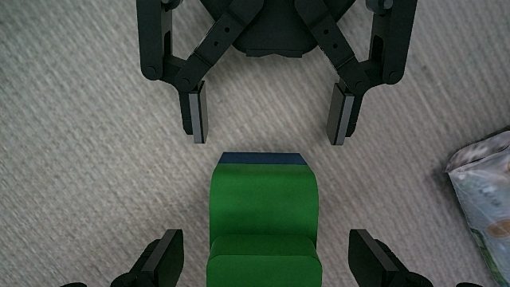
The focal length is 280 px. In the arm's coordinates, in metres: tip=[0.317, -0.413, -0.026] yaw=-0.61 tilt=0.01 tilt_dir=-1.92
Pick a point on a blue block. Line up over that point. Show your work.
Blue block: at (291, 159)
Going straight down, the gripper lands at: (264, 229)
Offset right in the picture ≈ 0.021 m
Offset up in the picture ≈ 0.029 m
Picture right, in the arm's axes = (cos(yaw), sin(yaw)) = (cos(-0.61), sin(-0.61)) = (0.820, -0.573)
Picture up, in the arm's axes = (-sin(yaw), cos(yaw)) = (0.573, 0.820)
Move = offset right * picture right + offset up * picture up = 0.021 * (0.820, -0.573) + 0.029 * (0.573, 0.820) = (0.034, 0.012) m
New position = tip + move = (0.317, -0.413) + (0.034, 0.012) = (0.351, -0.401) m
Distance to move = sqrt(0.034^2 + 0.012^2) = 0.036 m
Lined up already (within 0.02 m)? 0.036 >= 0.02, so no
